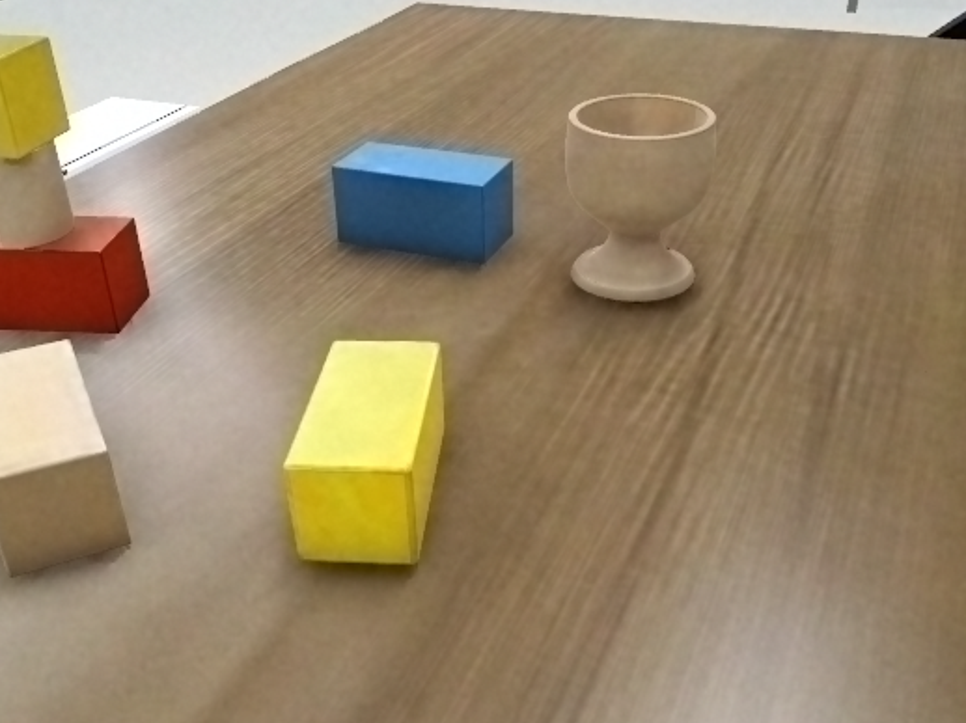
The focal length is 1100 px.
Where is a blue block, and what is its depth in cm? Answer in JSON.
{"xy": [469, 211], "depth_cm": 39.3}
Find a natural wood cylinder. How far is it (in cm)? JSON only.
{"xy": [30, 215], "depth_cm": 34.7}
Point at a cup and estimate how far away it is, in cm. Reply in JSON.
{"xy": [644, 179], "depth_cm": 34.6}
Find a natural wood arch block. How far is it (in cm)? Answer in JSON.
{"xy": [6, 405], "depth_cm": 27.4}
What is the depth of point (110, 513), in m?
0.27
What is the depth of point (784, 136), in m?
0.51
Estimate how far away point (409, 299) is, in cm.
38.1
